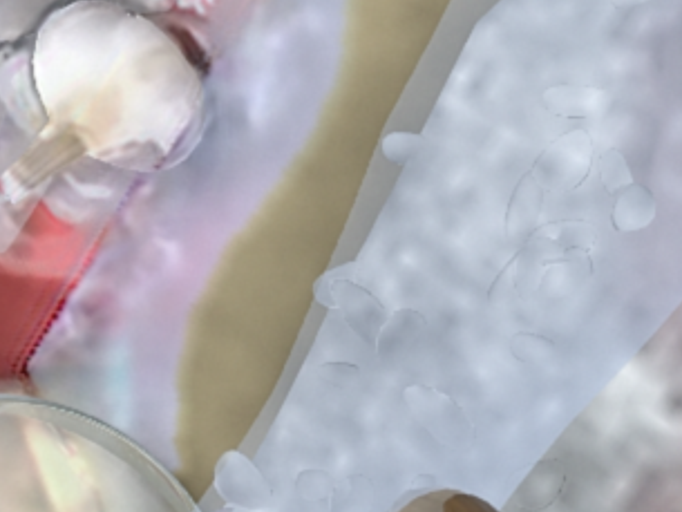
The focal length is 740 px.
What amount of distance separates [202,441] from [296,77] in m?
0.12

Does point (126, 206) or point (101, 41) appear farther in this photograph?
point (126, 206)

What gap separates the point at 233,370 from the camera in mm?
232

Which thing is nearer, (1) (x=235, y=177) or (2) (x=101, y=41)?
(2) (x=101, y=41)

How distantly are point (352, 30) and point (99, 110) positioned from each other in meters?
0.07

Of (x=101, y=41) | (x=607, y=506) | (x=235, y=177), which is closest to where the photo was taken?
(x=607, y=506)

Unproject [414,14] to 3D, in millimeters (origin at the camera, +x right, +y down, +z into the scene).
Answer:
(20, -64, 201)

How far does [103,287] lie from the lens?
23.3 cm

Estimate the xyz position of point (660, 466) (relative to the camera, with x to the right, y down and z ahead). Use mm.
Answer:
(63, 42, 137)

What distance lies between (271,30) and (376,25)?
28mm

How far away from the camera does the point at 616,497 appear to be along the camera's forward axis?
13.9 centimetres

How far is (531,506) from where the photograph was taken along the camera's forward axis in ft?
0.47

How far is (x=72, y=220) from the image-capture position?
0.758 ft

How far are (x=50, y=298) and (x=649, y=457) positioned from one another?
0.587 ft

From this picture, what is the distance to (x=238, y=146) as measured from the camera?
0.713 ft

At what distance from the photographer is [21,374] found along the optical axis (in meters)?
0.24

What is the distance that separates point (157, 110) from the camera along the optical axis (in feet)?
0.63
